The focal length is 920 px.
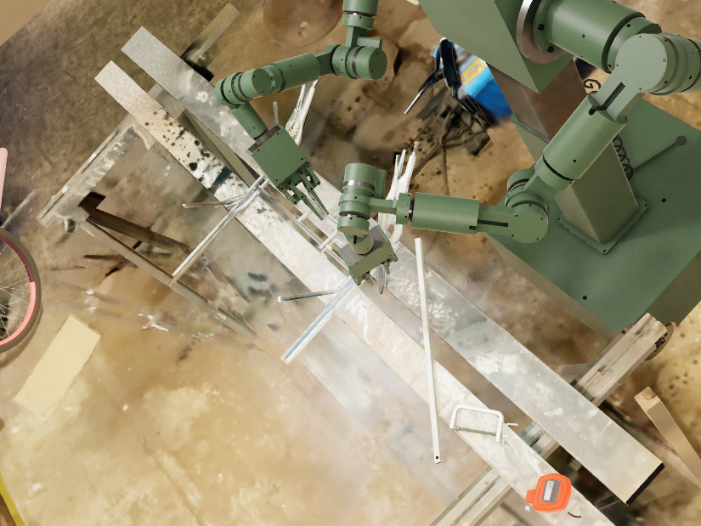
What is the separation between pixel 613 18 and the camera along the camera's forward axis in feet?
4.846

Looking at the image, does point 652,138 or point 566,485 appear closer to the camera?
point 566,485

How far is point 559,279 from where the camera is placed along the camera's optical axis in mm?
2508

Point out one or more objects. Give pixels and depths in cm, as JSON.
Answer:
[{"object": "red tape measure", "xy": [551, 493], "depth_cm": 169.5}, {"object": "silver locking pliers", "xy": [296, 118], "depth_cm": 231.9}, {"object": "grey metal bar", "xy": [424, 299], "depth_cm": 199.1}]

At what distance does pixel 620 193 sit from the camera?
2363mm

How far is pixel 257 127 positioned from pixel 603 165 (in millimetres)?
862

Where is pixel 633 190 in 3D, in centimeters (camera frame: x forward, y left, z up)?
(251.8, -76.8, 19.6)

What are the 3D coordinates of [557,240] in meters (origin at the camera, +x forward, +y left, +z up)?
(2.557, -0.572, 0.063)

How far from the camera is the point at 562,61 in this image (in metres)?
1.743

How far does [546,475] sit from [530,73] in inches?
29.20

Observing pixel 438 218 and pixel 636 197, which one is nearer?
pixel 438 218

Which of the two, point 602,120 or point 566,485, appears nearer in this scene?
point 602,120

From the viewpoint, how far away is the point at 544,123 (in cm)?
199.2

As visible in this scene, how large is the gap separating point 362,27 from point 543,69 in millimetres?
465

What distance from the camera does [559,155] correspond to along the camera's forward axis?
151.2cm

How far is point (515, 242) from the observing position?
2.610 m

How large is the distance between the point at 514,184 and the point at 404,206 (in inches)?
8.27

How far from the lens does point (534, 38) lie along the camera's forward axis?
157.8 centimetres
